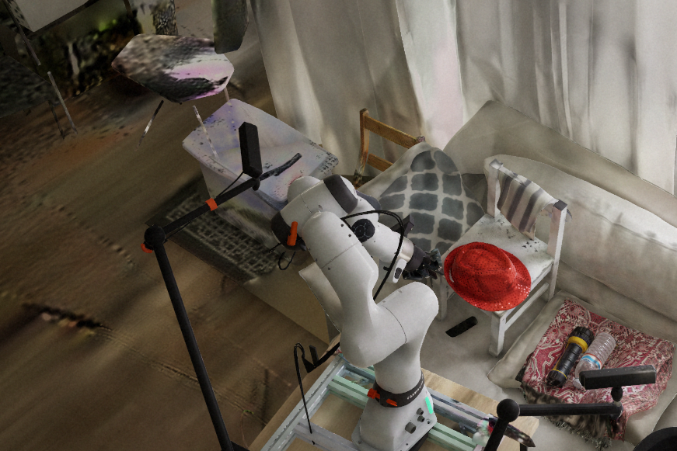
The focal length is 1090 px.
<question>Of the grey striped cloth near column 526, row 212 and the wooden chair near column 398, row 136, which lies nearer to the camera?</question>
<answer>Comparing how far the grey striped cloth near column 526, row 212 and the wooden chair near column 398, row 136 are from the camera, the nearer is the grey striped cloth.</answer>
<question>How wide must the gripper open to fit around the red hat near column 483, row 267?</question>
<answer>To fit around the red hat near column 483, row 267, the fingers should spread 0.18 m.</answer>
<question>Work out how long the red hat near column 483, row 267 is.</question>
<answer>The longest visible dimension of the red hat near column 483, row 267 is 0.27 m.</answer>
